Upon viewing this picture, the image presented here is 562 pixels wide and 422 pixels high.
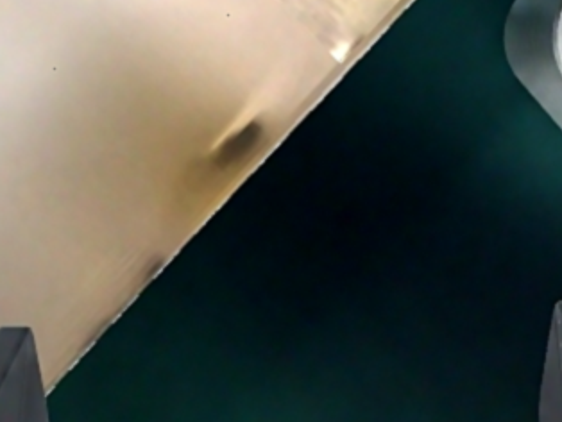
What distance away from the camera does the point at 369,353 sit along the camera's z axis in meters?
1.135

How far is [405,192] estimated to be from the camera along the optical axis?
1.118 meters

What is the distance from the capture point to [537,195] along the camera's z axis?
3.672ft

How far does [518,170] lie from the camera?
1117mm

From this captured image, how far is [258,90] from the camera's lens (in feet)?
1.231

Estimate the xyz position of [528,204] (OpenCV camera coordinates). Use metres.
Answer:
(0.205, -0.005, 1.120)

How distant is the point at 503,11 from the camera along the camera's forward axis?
1101 mm

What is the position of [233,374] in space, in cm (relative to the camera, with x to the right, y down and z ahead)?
(-4.0, 13.8, 113.6)

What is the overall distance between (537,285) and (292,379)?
221 mm

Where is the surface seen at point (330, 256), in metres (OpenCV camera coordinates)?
(0.041, 0.038, 1.125)

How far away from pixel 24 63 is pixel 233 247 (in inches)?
29.65

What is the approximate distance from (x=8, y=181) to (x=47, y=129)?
1.8cm

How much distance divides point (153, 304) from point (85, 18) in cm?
76.9

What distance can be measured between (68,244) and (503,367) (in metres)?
0.806

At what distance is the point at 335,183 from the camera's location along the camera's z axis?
1.117m

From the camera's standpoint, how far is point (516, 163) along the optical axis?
1116mm

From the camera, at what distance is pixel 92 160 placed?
0.377 metres
